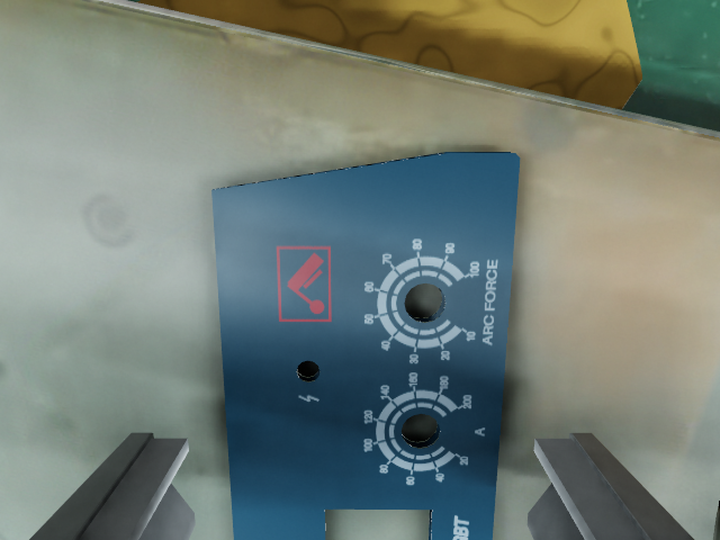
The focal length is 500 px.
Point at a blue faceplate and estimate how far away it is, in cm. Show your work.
Pixel: (291, 287)
Endpoints: (365, 166), (365, 509)
Apparent size = 509 - 166 = 343 px
Real size ≈ 7.9 cm
Depth = focal length · real size / apparent size = 500 · 7.9 / 343 = 11.5 cm
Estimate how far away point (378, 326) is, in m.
0.108
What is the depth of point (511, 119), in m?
0.103
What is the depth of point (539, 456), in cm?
10.2
